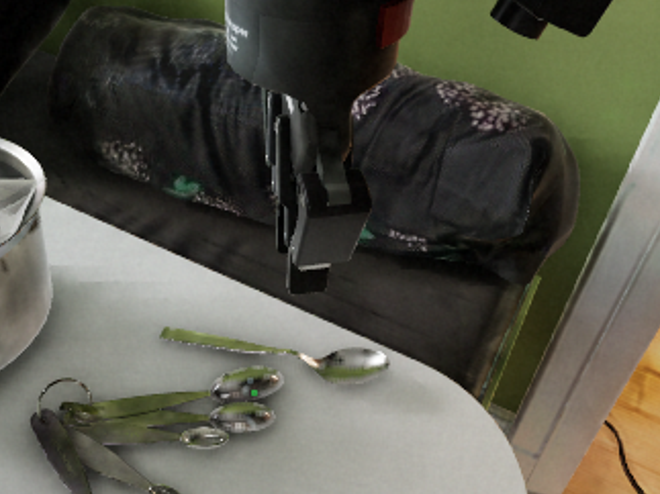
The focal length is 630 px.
How far back from the lens is the spoon at (356,362)? Give it in mm.
Answer:
446 mm
depth of pixel (644,274)
Give it in mm.
Answer:
901 mm
Which one is more distant from the lens: pixel (25,111) or pixel (244,109)?
Answer:
Pixel (25,111)
